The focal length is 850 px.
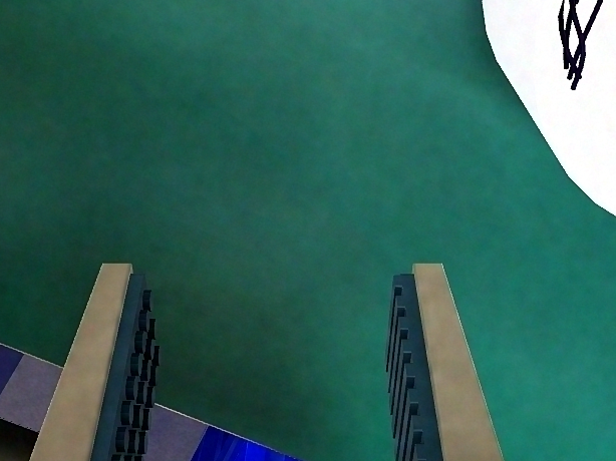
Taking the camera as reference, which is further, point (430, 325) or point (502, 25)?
point (502, 25)

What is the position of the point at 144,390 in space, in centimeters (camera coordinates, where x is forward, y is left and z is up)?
(11.9, 2.3, -2.2)

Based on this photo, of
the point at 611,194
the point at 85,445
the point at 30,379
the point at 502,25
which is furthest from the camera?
the point at 30,379

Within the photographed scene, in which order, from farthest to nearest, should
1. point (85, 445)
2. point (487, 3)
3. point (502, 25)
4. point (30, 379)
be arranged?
point (30, 379), point (487, 3), point (502, 25), point (85, 445)

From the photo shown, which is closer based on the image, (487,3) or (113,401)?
(113,401)

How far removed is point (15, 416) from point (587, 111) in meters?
0.81

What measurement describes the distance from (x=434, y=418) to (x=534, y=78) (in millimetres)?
111

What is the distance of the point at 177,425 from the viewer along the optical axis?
2.967 ft

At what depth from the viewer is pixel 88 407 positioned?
104 millimetres

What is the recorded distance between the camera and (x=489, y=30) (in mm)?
257

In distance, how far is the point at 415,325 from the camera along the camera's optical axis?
0.12m

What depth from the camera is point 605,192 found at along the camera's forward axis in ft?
0.67

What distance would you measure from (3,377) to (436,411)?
56.8 cm

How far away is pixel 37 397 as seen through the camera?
895 millimetres

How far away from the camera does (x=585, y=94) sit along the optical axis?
23.1 cm

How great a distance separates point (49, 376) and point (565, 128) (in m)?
0.77

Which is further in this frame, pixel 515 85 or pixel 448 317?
pixel 515 85

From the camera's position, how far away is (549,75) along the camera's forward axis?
0.19 meters

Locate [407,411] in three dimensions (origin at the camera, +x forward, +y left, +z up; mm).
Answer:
(108, -13, -23)

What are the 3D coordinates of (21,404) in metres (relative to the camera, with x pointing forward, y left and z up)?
(0.900, 0.304, -0.185)

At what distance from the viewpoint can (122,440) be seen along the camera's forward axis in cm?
10.4

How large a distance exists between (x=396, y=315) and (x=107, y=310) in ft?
0.13

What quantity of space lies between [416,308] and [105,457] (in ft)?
0.15
